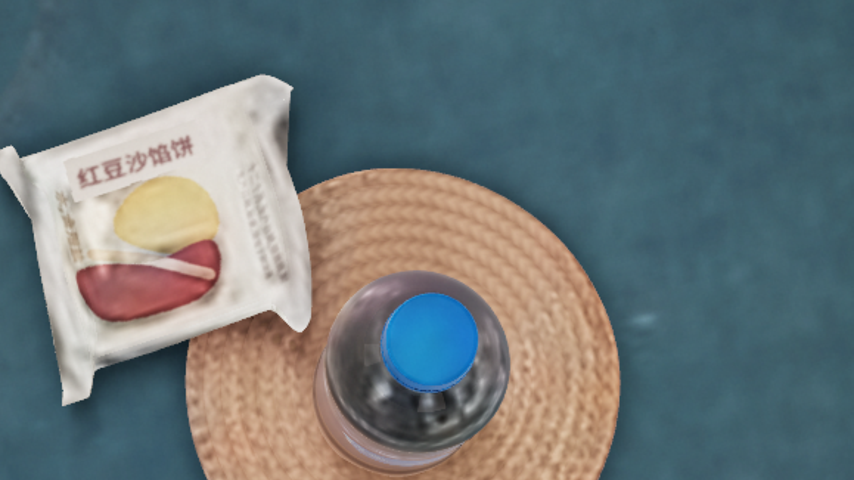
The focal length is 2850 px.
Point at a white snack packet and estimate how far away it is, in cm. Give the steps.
Position in the image: (124, 269)
Endpoints: (41, 274), (299, 201)
Span in the image = √((299 - 41)² + (274 - 201)²) = 268 px
True span ≈ 9.6 cm
Distance from the camera = focal length × true span / span in the image = 2850 × 9.6 / 268 = 102.1 cm
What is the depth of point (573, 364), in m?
1.031
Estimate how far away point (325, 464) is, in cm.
102.2
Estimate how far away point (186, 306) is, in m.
1.007
